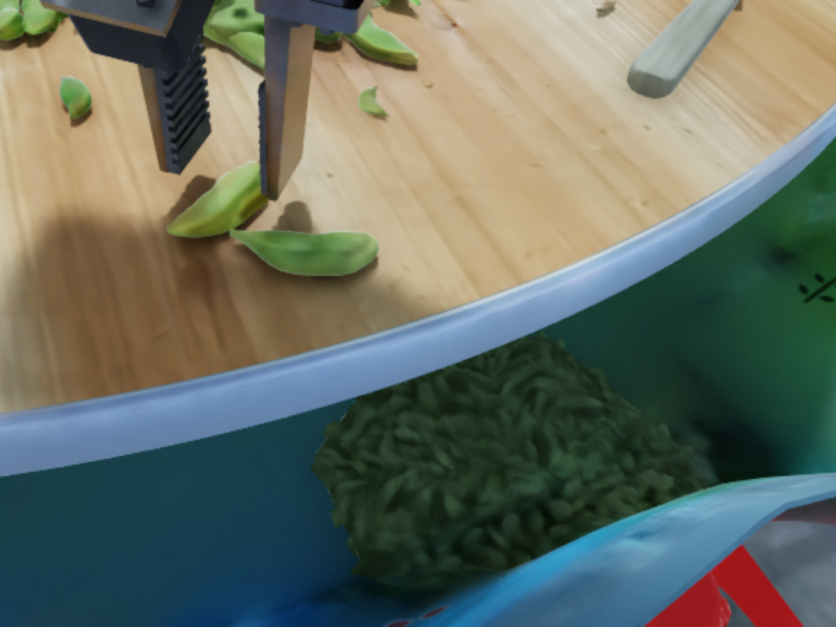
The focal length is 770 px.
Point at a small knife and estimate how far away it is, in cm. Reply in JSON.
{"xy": [701, 23], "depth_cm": 33.1}
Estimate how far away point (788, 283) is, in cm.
47.1
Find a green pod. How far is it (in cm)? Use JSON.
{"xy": [299, 253], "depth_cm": 23.2}
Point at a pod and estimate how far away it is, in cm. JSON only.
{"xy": [237, 190], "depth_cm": 24.7}
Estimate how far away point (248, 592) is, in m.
0.337
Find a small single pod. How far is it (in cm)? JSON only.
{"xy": [71, 92], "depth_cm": 27.8}
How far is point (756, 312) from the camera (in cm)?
46.5
